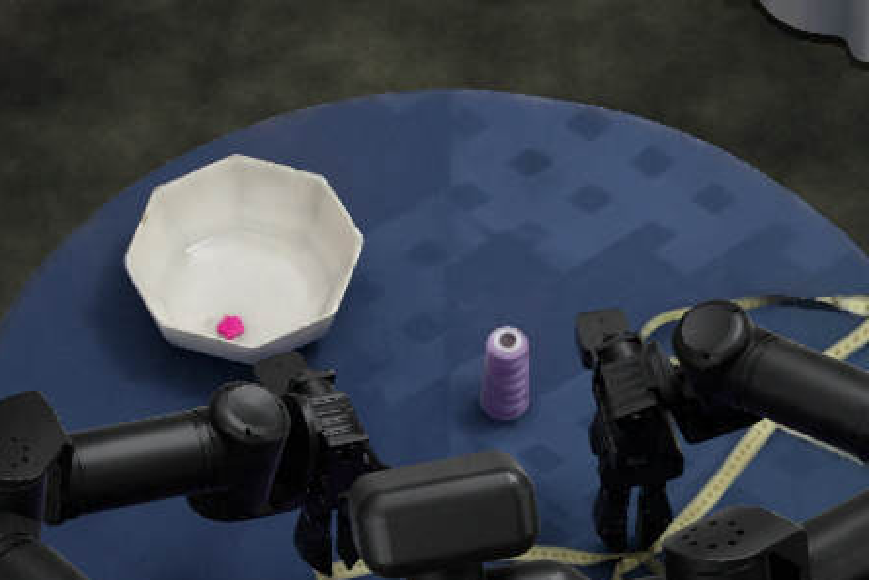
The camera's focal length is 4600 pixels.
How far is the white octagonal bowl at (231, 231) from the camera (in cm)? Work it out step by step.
True size ≈ 21.9 cm
Opposite edges: (136, 230), (347, 286)
Size in pixels = √((347 − 136)² + (286 − 230)²) = 218 px
Distance = focal length × true size / size in pixels = 4600 × 21.9 / 218 = 462.1 cm
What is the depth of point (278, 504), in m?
4.211
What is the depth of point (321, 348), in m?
4.622
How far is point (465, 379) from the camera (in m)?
4.592
